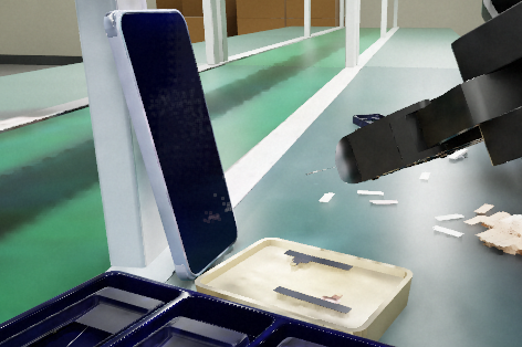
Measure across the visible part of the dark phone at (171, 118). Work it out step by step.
Real span ≈ 15.2 cm
Edge pixels: (140, 10), (214, 261)
Apparent span = √((214 − 140)² + (261 − 10)²) = 262 px
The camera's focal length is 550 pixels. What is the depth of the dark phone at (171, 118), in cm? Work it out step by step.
Depth = focal length × real span / apparent span = 550 × 15.2 / 262 = 31.9 cm
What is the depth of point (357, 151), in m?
0.29
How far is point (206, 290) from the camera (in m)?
0.28
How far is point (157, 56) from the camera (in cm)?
31.0
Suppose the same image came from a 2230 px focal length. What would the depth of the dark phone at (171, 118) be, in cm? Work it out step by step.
Depth = focal length × real span / apparent span = 2230 × 15.2 / 262 = 129.4 cm
